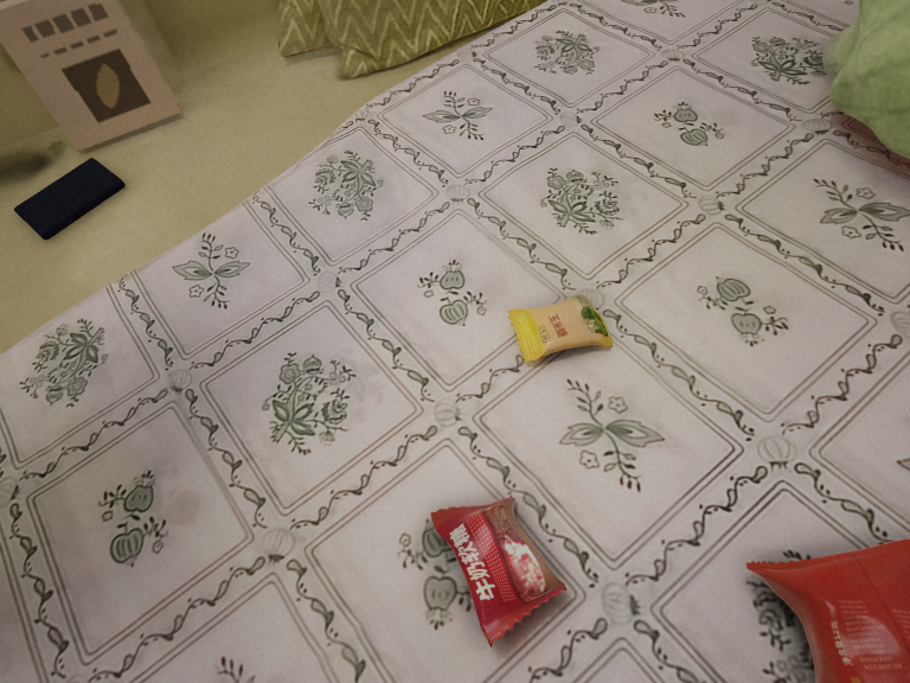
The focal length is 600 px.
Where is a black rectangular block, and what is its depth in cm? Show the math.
Position in the image: (97, 184)
Edge pixels: (29, 225), (110, 170)
Size in pixels = sqrt((110 - 29)**2 + (225 - 170)**2) = 98 px
True size ~ 13.9 cm
Depth = focal length * true size / size in pixels = 600 * 13.9 / 98 = 85.1 cm
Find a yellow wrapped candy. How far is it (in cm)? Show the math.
Position in the image: (549, 334)
Edge pixels: (516, 338), (602, 319)
Size in pixels = sqrt((602 - 516)**2 + (338 - 319)**2) = 88 px
True size ~ 4.1 cm
Depth = focal length * true size / size in pixels = 600 * 4.1 / 88 = 28.0 cm
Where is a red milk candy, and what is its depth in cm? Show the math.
Position in the image: (476, 546)
Edge pixels: (475, 505), (526, 615)
Size in pixels = sqrt((526 - 475)**2 + (615 - 505)**2) = 121 px
True size ~ 4.5 cm
Depth = focal length * true size / size in pixels = 600 * 4.5 / 121 = 22.3 cm
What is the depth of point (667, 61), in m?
0.379
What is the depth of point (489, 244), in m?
0.314
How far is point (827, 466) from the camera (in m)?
0.230
